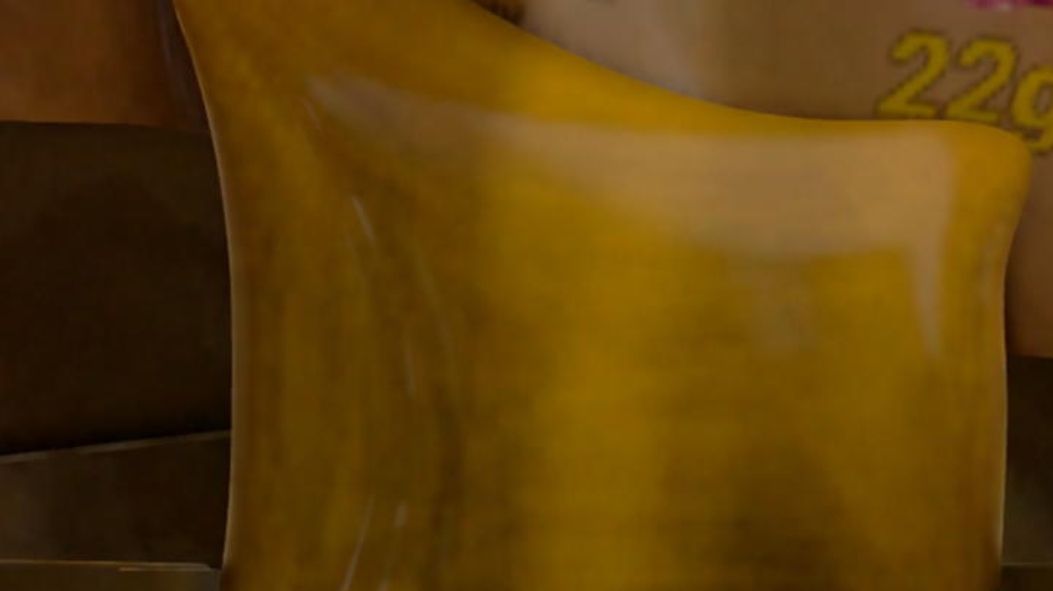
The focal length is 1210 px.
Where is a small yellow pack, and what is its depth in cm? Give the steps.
Pixel: (724, 507)
Edges: (232, 397), (1007, 414)
Span in the image = √((1007 - 232)² + (414 - 397)²) = 775 px
Physical span ≈ 5.3 cm
Distance from the camera = focal length × physical span / span in the image = 1210 × 5.3 / 775 = 8.3 cm
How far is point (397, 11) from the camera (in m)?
0.080
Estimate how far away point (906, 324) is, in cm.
7.9
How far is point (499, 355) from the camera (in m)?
0.078
